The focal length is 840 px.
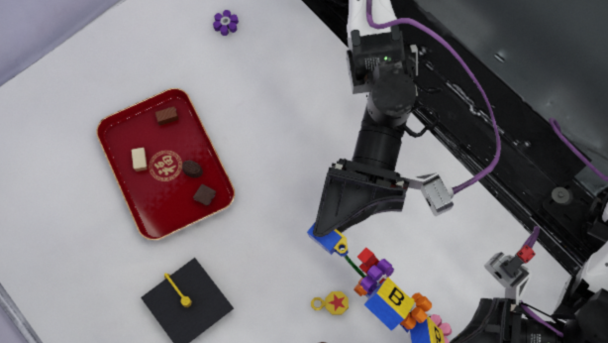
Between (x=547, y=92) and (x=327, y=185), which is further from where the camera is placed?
(x=547, y=92)

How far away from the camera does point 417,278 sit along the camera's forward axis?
4.350ft

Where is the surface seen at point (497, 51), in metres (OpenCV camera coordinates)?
(0.336, -0.209, 1.466)

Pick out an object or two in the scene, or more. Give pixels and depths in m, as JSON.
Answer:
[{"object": "lei", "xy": [396, 308], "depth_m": 0.950}, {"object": "mortarboard", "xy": [194, 288], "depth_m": 1.310}, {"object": "red tray", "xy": [155, 197], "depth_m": 1.387}, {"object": "medal", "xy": [335, 299], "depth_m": 1.308}]

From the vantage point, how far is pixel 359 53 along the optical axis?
1091 millimetres

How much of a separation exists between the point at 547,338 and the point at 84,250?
734 mm

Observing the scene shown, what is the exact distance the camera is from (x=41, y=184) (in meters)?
1.406

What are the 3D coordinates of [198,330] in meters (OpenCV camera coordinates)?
(-0.161, 0.243, 1.286)

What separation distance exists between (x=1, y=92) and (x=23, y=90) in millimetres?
38

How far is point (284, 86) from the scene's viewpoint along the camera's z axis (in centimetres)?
145.8

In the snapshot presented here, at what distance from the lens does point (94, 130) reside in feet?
4.723

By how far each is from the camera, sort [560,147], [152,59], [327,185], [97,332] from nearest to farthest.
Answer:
[327,185] → [97,332] → [560,147] → [152,59]

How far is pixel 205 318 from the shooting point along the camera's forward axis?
50.87 inches

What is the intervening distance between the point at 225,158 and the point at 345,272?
279mm

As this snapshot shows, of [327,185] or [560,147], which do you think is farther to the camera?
[560,147]

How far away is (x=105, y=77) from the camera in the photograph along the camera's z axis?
1476 millimetres

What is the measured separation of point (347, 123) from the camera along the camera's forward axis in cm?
142.8

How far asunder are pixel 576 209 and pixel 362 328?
391 mm
